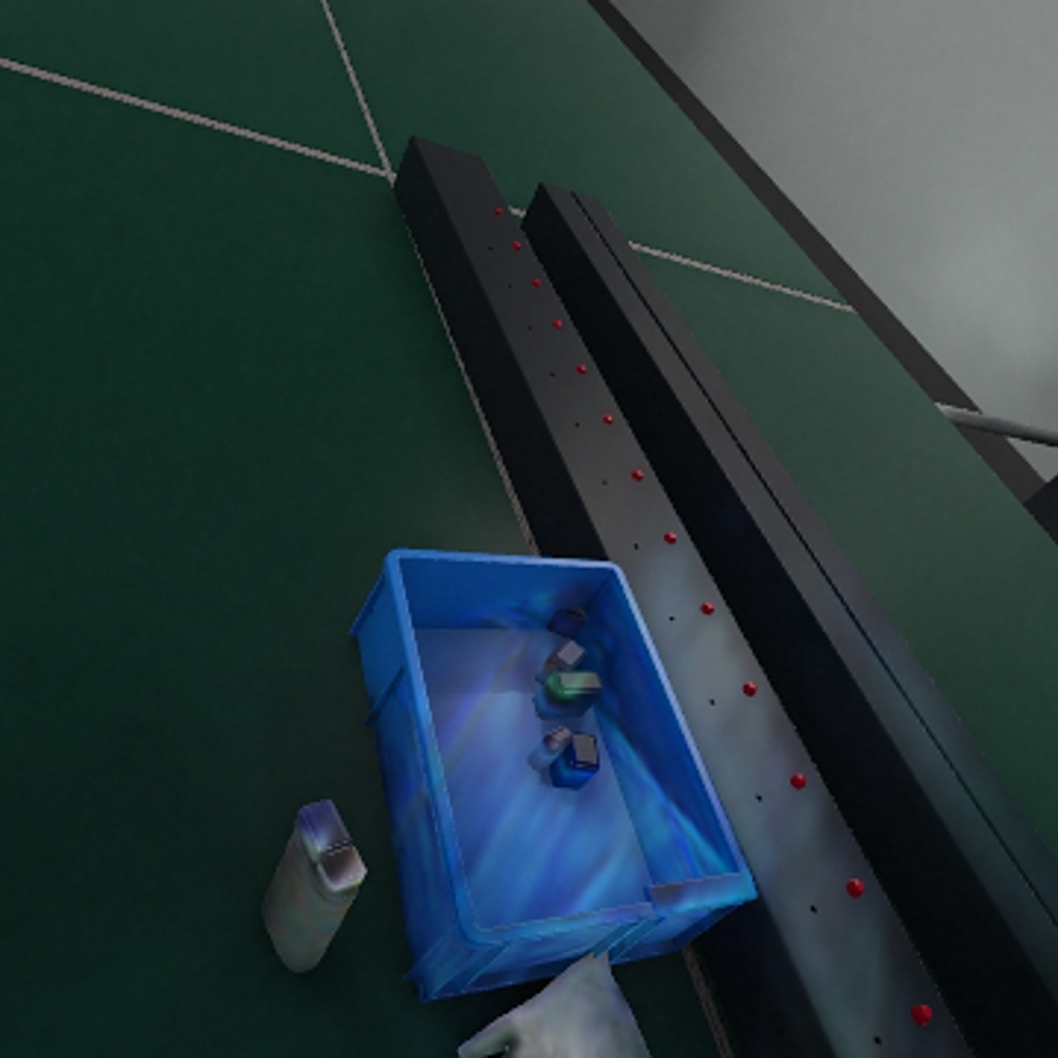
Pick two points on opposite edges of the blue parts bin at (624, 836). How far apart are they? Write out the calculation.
True span: about 13.8 cm
Edge pixels: (382, 781), (687, 720)
Apparent span = sqrt((687 - 382)^2 + (781 - 720)^2) = 311 px
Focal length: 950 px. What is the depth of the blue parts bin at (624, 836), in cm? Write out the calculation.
Depth = focal length * true span / apparent span = 950 * 13.8 / 311 = 42.2 cm
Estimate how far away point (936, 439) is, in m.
0.994
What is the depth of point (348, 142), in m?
0.884
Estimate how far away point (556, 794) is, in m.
0.445
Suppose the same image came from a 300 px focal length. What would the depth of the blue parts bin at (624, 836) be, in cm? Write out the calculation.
Depth = focal length * true span / apparent span = 300 * 13.8 / 311 = 13.3 cm
